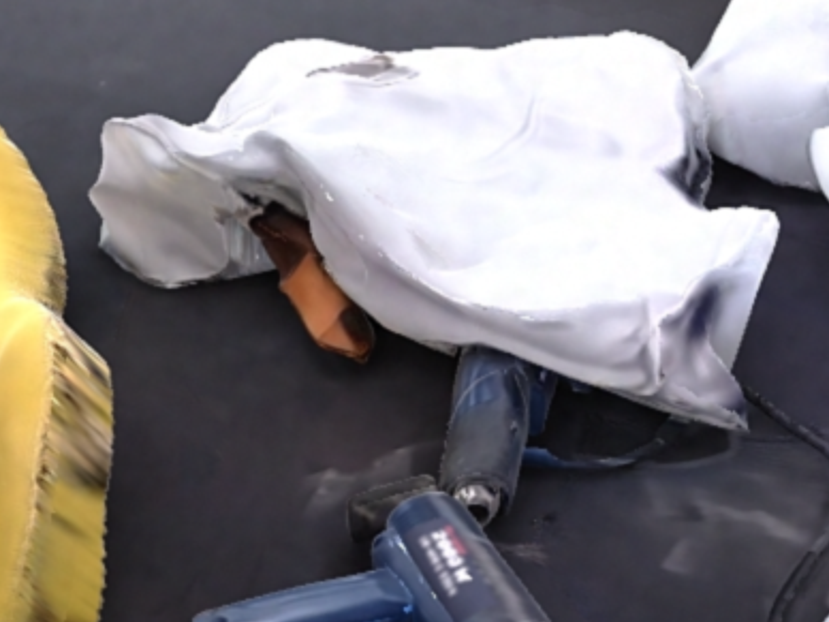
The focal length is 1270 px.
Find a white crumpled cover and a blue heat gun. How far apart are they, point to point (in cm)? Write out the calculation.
White crumpled cover: at (560, 244), depth ≈ 106.8 cm
Blue heat gun: at (464, 608), depth ≈ 78.7 cm
Difference across the image ≈ 28.3 cm
Depth difference = 106.8 − 78.7 = 28.1 cm
Straight-line distance = √(difference across the image² + depth difference²) = √(28.3² + 28.1²) = 39.9 cm
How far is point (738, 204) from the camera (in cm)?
126.4
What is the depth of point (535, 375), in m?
0.99
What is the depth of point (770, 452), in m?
0.98
